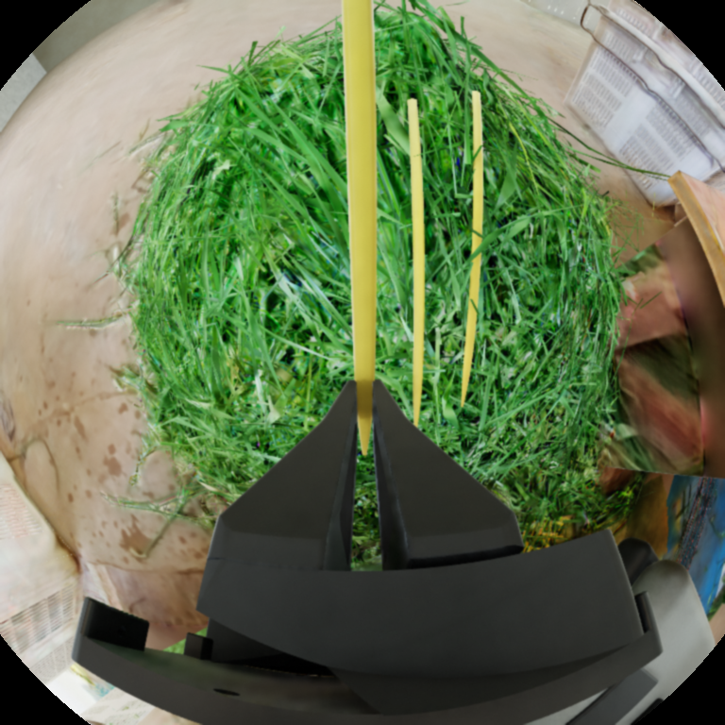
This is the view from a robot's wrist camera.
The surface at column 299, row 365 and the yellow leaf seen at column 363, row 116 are 23.8 centimetres apart.
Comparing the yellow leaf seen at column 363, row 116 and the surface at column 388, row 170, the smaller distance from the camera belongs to the yellow leaf seen at column 363, row 116.
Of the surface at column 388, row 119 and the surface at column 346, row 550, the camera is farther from the surface at column 388, row 119.
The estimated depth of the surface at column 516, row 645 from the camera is 2.7 centimetres.
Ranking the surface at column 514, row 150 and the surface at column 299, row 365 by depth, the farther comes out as the surface at column 299, row 365.
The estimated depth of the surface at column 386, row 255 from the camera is 20.8 centimetres.
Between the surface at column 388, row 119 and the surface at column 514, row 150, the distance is 10.2 centimetres.
